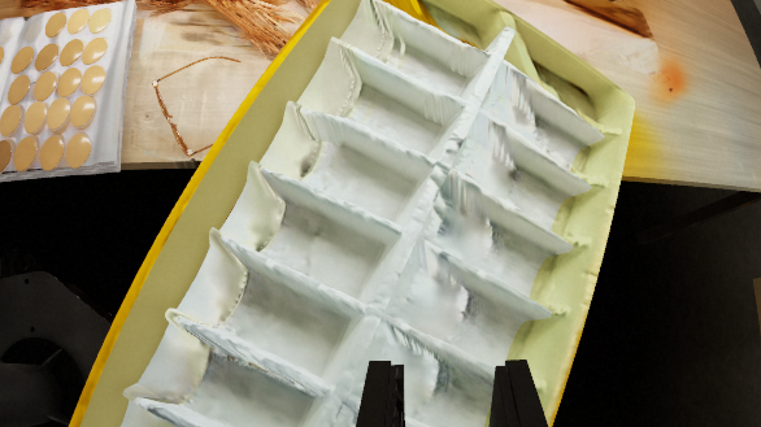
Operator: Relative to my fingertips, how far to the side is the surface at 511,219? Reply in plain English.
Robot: To be in line with the surface at 511,219, the fingertips should slide 8.2 centimeters to the right.
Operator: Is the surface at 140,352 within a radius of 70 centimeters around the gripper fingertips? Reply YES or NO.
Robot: YES.
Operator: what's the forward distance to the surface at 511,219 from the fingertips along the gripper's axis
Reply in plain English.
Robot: Looking down the gripper's axis, the fingertips are behind the surface at 511,219 by 35.0 centimeters.
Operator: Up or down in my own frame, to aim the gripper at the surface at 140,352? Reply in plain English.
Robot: To aim directly at the surface at 140,352, the end effector must shift, in its own frame, down.
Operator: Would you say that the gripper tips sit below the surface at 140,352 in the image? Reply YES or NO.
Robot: YES.
